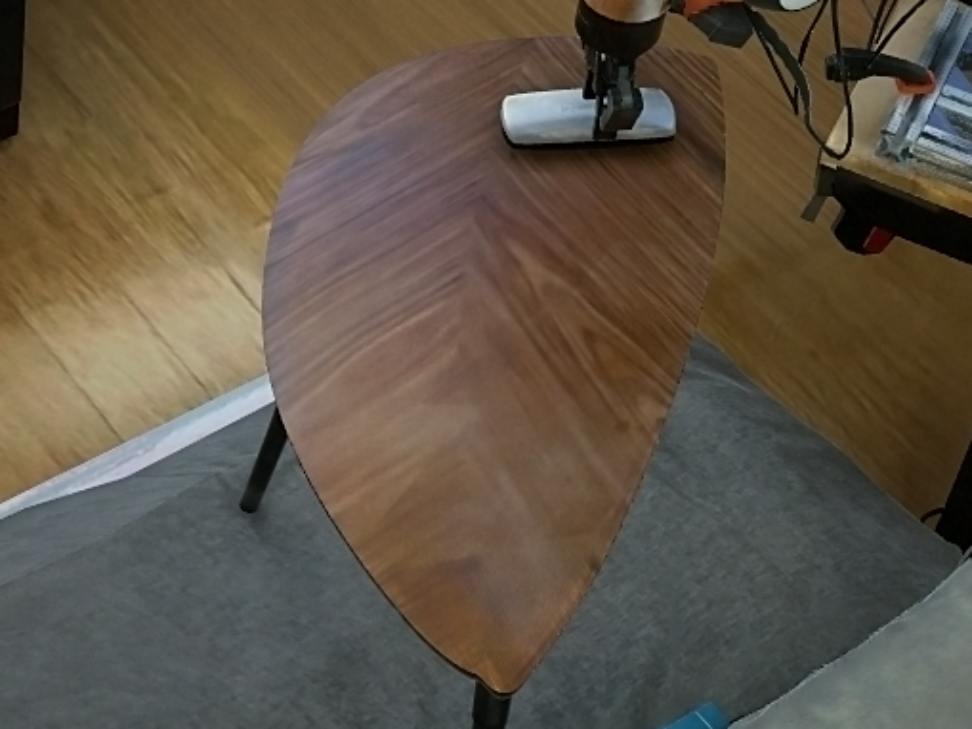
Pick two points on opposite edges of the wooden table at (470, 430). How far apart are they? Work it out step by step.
Actual size ≈ 31.8 cm
Endpoints: (269, 380), (645, 474)
Apparent size = sqrt((645 - 269)^2 + (474 - 380)^2) = 388 px
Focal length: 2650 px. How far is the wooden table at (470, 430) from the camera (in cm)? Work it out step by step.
Distance = focal length * actual size / apparent size = 2650 * 31.8 / 388 = 217.2 cm
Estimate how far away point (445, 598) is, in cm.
203.6
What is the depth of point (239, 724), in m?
2.488
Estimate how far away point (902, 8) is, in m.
3.002
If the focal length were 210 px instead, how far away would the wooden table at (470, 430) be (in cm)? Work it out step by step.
Distance = focal length * actual size / apparent size = 210 * 31.8 / 388 = 17.2 cm
